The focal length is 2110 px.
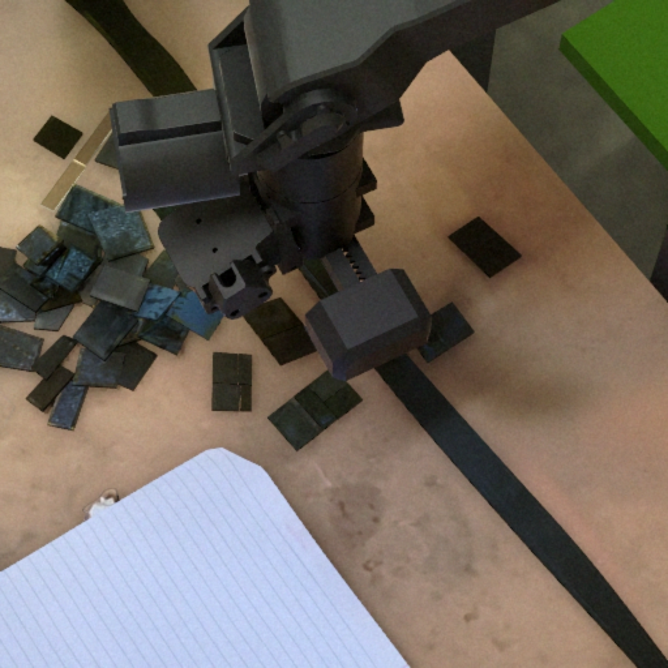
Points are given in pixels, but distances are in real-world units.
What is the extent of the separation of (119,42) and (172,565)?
37.5 centimetres

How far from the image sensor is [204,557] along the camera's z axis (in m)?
1.24

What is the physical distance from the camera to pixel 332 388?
1.30m

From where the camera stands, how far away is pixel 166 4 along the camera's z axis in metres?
1.42

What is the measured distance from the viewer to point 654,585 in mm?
1246

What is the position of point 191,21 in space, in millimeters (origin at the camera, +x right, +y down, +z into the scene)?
(-96, -210, 1418)

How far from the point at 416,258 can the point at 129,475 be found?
231 mm

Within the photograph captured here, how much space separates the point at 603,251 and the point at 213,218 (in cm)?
30.8

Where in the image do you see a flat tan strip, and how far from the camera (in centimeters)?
(65, 179), 136.0 centimeters

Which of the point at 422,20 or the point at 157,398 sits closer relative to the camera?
the point at 422,20

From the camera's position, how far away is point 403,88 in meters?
1.03

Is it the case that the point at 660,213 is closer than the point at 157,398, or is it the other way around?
the point at 157,398

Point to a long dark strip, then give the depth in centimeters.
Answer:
(562, 569), 124.7 centimeters

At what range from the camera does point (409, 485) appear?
1272mm

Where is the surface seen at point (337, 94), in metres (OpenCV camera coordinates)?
(0.002, -0.115, 1.013)

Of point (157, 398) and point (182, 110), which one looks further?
point (157, 398)

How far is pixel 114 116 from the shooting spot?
3.481 feet

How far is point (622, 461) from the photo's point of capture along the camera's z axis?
50.43 inches

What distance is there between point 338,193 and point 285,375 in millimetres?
215
